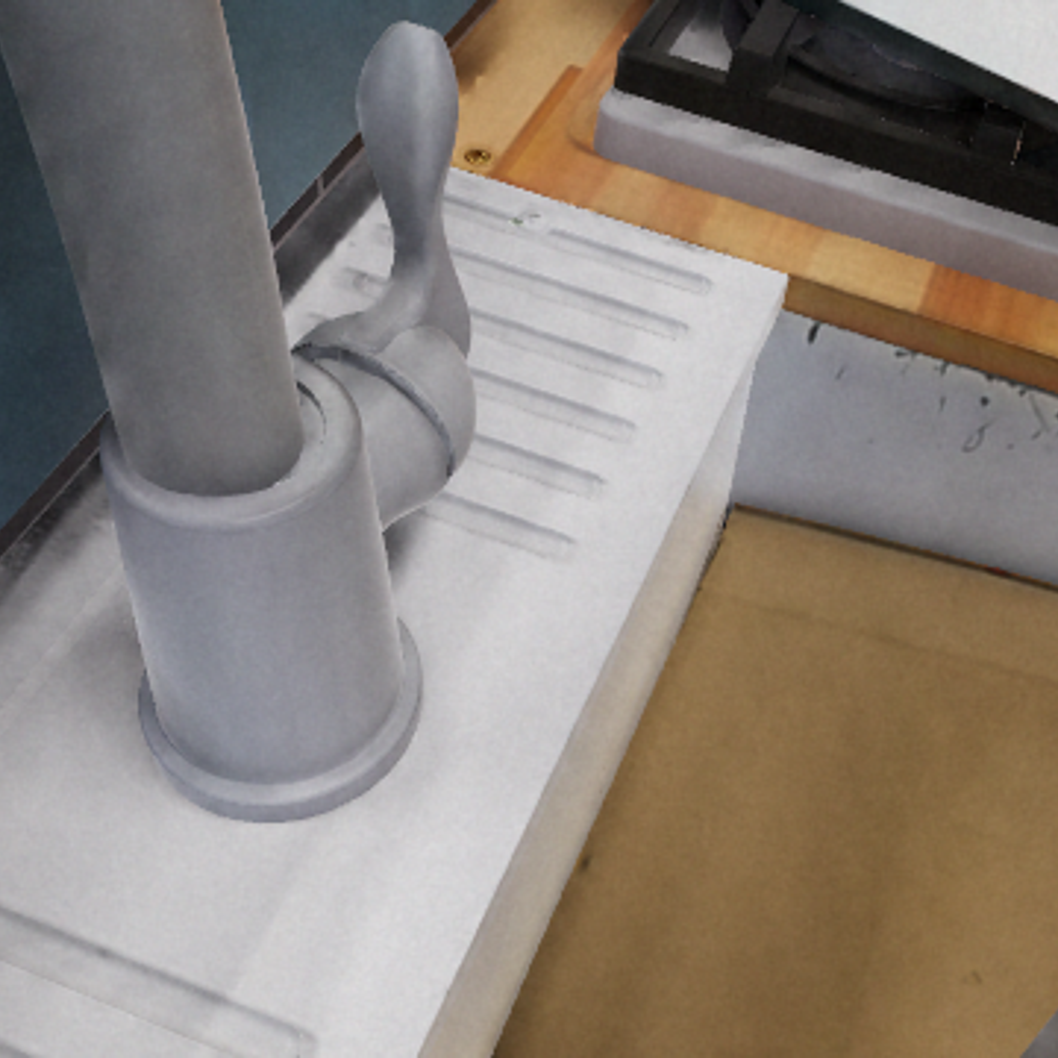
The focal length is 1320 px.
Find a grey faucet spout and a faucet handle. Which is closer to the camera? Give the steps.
Grey faucet spout: pixel (136, 101), depth ≈ 13.3 cm
Faucet handle: pixel (424, 339), depth ≈ 22.2 cm
Compare the depths: 13.3 < 22.2
Answer: grey faucet spout
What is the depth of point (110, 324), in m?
0.158
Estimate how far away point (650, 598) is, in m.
0.318
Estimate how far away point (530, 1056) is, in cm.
30.9
